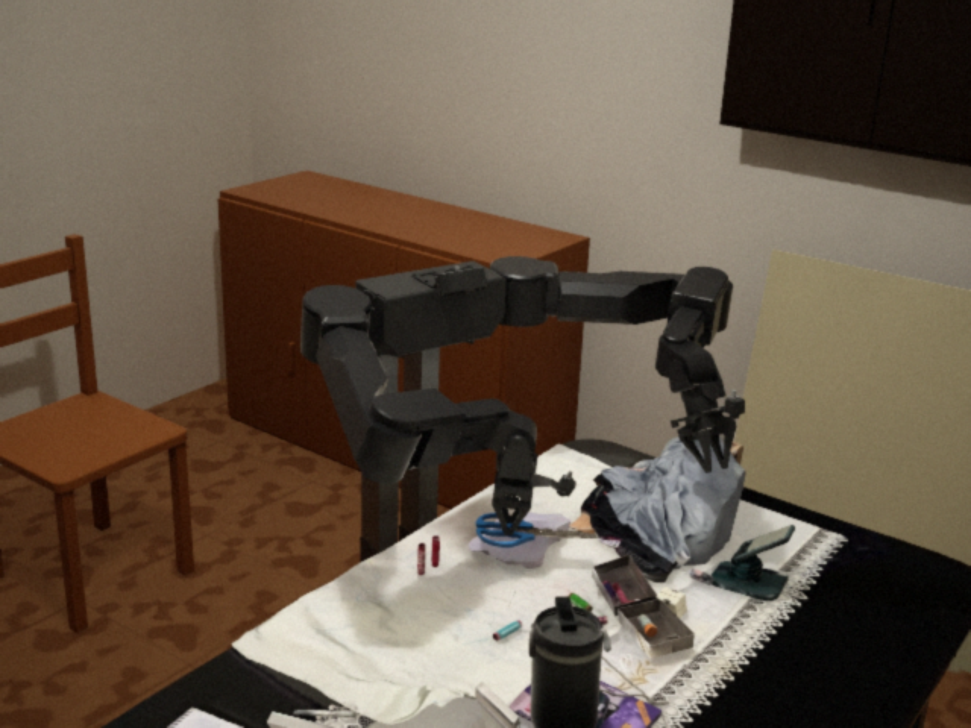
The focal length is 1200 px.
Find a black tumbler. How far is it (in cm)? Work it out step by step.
Pixel: (574, 680)
Edges: (531, 684), (599, 687)
Size in pixels = √((599 - 531)² + (687 - 684)²) = 68 px
Actual size ≈ 9.0 cm
Distance = focal length × actual size / size in pixels = 1200 × 9.0 / 68 = 158.8 cm
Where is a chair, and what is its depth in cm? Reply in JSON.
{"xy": [69, 449], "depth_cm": 314.3}
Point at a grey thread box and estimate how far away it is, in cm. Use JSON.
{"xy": [672, 630], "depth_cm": 196.0}
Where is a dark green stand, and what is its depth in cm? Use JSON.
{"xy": [739, 572], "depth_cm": 209.3}
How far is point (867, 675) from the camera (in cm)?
189.6
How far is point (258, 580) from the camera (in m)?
3.420
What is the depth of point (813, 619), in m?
2.034
